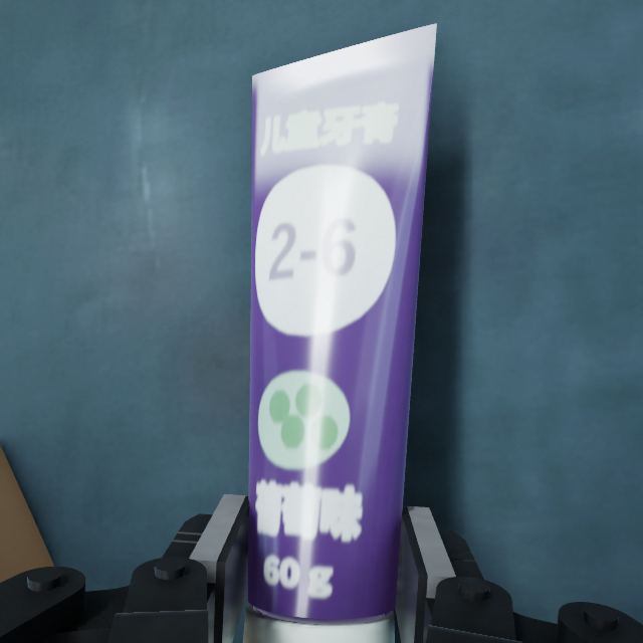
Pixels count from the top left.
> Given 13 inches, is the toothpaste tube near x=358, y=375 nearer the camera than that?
yep
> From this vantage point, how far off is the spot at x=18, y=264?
Somewhere near 8.8 inches.
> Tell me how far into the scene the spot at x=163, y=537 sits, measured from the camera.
7.6 inches, roughly.
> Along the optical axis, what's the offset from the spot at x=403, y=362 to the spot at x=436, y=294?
Depth difference is 1.5 inches.
